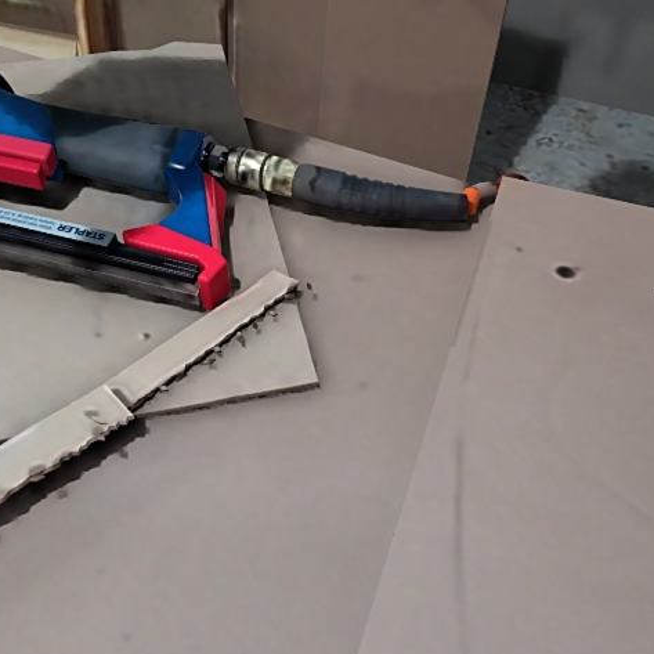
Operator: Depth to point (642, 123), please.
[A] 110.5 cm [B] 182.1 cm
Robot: [B]
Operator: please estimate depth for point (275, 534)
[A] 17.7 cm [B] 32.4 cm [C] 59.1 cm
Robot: [B]
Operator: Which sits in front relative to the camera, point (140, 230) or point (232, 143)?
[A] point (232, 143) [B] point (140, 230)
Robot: [B]
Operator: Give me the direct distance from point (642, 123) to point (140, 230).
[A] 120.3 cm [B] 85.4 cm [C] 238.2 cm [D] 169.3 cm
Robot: [D]
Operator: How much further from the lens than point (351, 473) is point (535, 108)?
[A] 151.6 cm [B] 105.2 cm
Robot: [A]
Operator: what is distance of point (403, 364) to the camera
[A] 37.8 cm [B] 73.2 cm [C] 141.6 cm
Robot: [A]
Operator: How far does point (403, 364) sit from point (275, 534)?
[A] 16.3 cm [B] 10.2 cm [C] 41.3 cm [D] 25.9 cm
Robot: [B]
